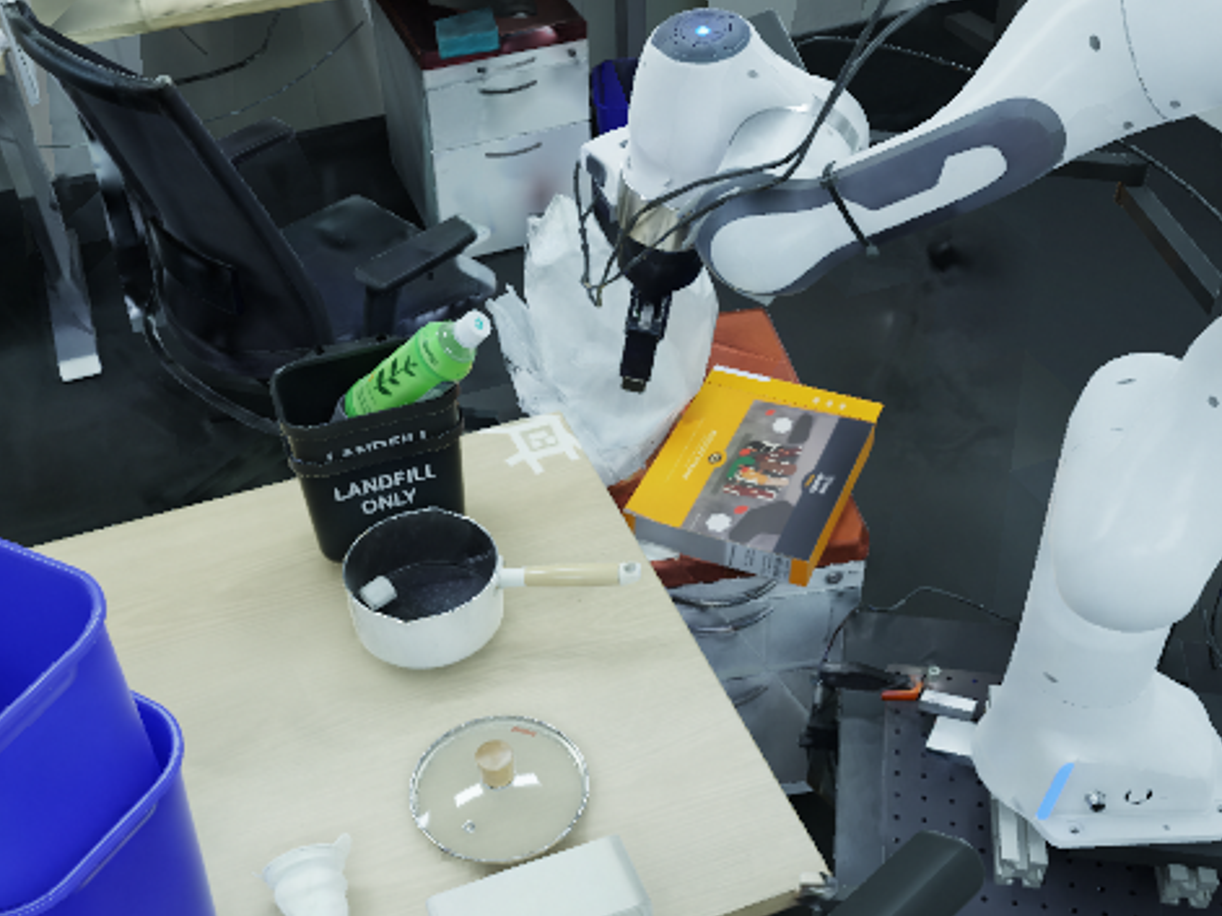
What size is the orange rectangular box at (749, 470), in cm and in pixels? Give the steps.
True span: about 25.8 cm
Edges: (664, 447), (847, 497)
Apparent span = sqrt((847 - 664)^2 + (497 - 447)^2) = 190 px
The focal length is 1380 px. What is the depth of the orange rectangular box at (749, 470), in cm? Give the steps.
Distance = focal length * true span / apparent span = 1380 * 25.8 / 190 = 187.4 cm
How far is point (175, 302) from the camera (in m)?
2.490
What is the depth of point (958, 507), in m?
2.675
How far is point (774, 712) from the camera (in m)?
2.034
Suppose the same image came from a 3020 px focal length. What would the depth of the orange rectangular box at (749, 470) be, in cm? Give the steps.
Distance = focal length * true span / apparent span = 3020 * 25.8 / 190 = 410.1 cm
